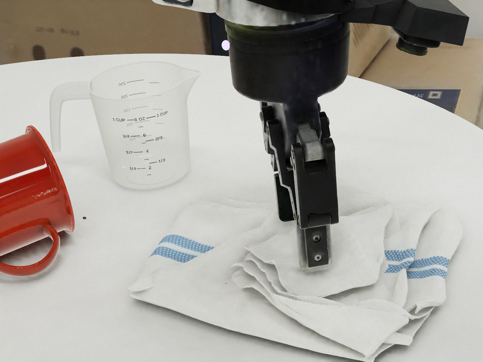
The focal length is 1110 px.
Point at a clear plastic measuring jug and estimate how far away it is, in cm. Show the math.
Location: (156, 126)
Edges: (114, 179), (128, 62)
Size in the image = √((128 − 114)² + (179 − 62)²) = 118 px
True size ≈ 10.1 cm
Distance from the camera = focal length × true size / size in the image = 1110 × 10.1 / 118 = 95.0 cm
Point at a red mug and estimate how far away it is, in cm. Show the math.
Location: (25, 157)
Edges: (37, 130), (37, 273)
Size in the image = 273 − 130 = 143 px
True size ≈ 10.7 cm
Distance from the camera = focal length × true size / size in the image = 1110 × 10.7 / 143 = 83.1 cm
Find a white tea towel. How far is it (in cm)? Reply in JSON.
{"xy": [237, 270], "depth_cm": 77.1}
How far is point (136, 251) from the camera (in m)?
0.837
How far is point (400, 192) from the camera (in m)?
0.876
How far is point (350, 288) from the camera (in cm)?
72.9
